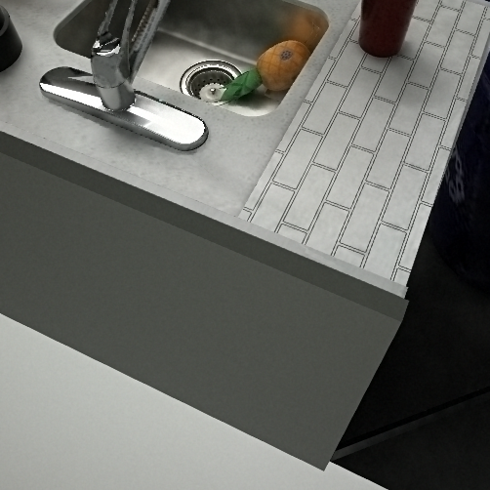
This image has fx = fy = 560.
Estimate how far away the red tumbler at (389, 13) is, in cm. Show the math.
Real span ≈ 7.5 cm
Edge pixels: (360, 10), (411, 16)
Apparent span = √((411 − 360)² + (16 − 10)²) = 51 px
Distance from the camera = focal length × real span / apparent span = 560 × 7.5 / 51 = 82.4 cm
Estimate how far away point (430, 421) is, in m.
1.376
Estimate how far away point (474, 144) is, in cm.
124.9
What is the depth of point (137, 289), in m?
0.791
